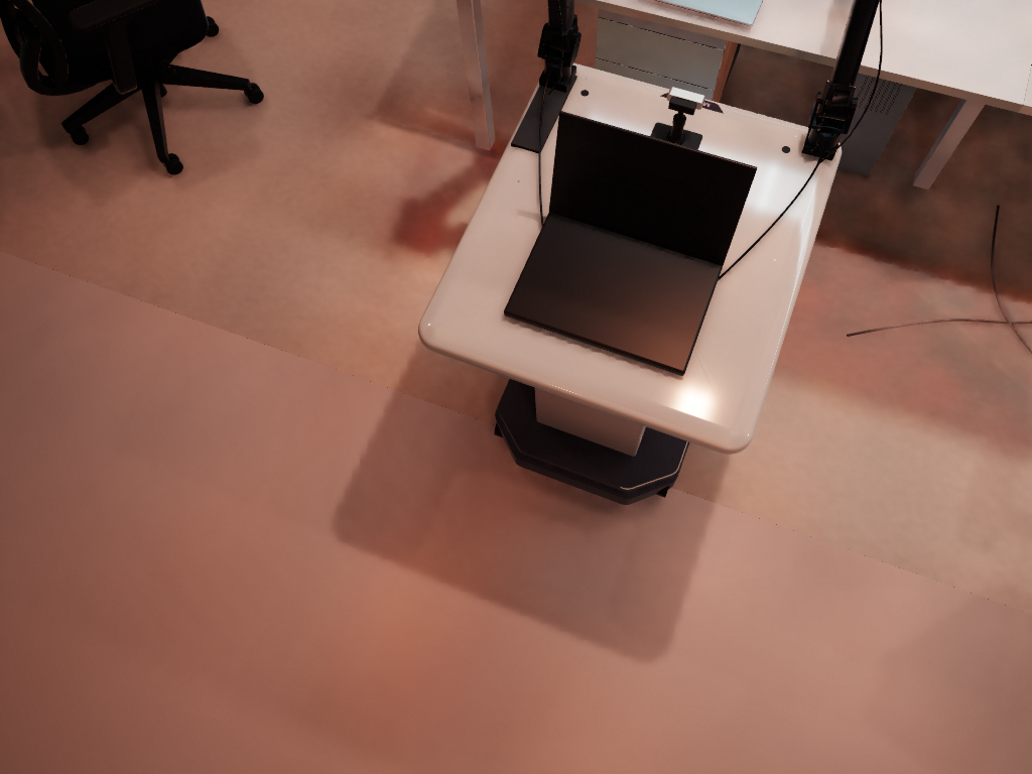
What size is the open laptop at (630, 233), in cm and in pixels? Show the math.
Physical span ≈ 40.6 cm
Edges: (598, 347), (658, 139)
Span in the image = √((658 - 598)² + (347 - 139)²) = 216 px
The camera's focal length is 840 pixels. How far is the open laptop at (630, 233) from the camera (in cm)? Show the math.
Distance = focal length · physical span / span in the image = 840 · 40.6 / 216 = 157.9 cm
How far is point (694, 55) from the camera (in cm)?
231.7
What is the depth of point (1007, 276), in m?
2.522
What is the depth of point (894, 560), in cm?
221.2
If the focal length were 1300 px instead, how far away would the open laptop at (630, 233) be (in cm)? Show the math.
Distance = focal length · physical span / span in the image = 1300 · 40.6 / 216 = 244.4 cm
